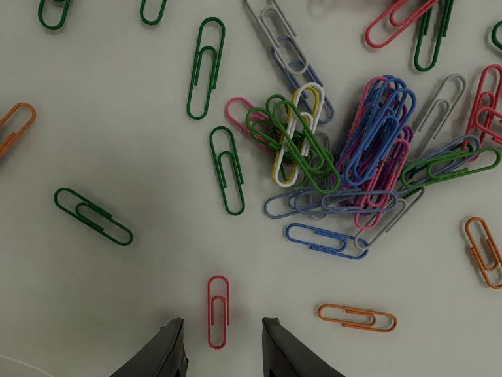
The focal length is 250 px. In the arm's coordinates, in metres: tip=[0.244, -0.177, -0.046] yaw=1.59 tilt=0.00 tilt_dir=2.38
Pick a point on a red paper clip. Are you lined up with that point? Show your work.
Red paper clip: at (224, 342)
Spot straight below the gripper: (221, 305)
Error right in the picture ≈ 0.001 m
Error up in the picture ≈ -0.014 m
Picture right, in the arm's axes = (cos(yaw), sin(yaw)) = (cos(1.59), sin(1.59)) = (-0.019, 1.000)
Picture up, in the arm's axes = (-sin(yaw), cos(yaw)) = (-1.000, -0.019)
Move = error right * picture right + error up * picture up = 0.001 * (-0.019, 1.000) + (-0.014) * (-1.000, -0.019) = (0.014, 0.001) m
Goal = tip + move = (0.244, -0.177) + (0.014, 0.001) = (0.258, -0.176) m
Distance to move = sqrt(0.014^2 + 0.001^2) = 0.014 m
Lined up (within 0.02 m)? 0.014 < 0.02, so yes
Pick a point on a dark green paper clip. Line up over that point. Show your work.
Dark green paper clip: at (90, 224)
Spot straight below the gripper: (221, 305)
Error right in the picture ≈ -0.047 m
Error up in the picture ≈ 0.034 m
Picture right, in the arm's axes = (cos(yaw), sin(yaw)) = (cos(1.59), sin(1.59)) = (-0.019, 1.000)
Picture up, in the arm's axes = (-sin(yaw), cos(yaw)) = (-1.000, -0.019)
Move = error right * picture right + error up * picture up = -0.047 * (-0.019, 1.000) + 0.034 * (-1.000, -0.019) = (-0.033, -0.048) m
Goal = tip + move = (0.244, -0.177) + (-0.033, -0.048) = (0.211, -0.225) m
Distance to move = sqrt((-0.033)^2 + (-0.048)^2) = 0.058 m
Lined up already (within 0.02 m)? 0.058 >= 0.02, so no
